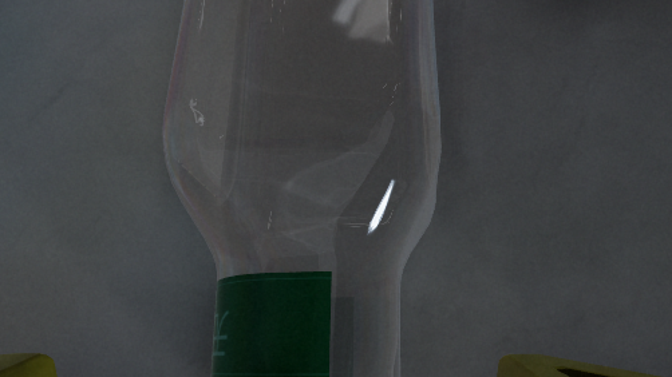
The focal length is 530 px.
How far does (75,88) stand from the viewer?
181 mm

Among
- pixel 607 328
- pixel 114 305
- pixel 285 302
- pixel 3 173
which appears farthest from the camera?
pixel 3 173

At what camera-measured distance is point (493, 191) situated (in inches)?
5.73

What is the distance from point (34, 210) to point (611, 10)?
189mm

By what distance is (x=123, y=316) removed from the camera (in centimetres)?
14.7

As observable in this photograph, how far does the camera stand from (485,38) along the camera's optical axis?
0.165m

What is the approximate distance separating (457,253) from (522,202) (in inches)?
0.90

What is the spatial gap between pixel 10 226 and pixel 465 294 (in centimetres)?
13.8

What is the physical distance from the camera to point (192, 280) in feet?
0.486

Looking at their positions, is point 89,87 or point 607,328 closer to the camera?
point 607,328

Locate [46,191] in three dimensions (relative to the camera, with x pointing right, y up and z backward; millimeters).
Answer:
(-91, -1, -166)

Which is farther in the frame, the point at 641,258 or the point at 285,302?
the point at 641,258

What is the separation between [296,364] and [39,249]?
10.7 cm

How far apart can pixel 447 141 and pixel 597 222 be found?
0.148 feet

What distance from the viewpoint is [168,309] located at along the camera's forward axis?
146 millimetres

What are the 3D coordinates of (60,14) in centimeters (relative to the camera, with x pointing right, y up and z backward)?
(-10.2, 6.4, -19.5)

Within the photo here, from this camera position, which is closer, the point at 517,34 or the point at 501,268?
the point at 501,268

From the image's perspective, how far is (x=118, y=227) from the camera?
0.518 ft

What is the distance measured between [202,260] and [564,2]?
13.6cm

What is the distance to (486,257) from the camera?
0.139m

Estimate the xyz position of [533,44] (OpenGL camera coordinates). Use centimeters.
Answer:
(6.0, 4.4, -16.2)

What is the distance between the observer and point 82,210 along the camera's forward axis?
0.162m

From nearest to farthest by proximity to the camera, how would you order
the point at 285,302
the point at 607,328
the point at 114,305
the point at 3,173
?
the point at 285,302 → the point at 607,328 → the point at 114,305 → the point at 3,173
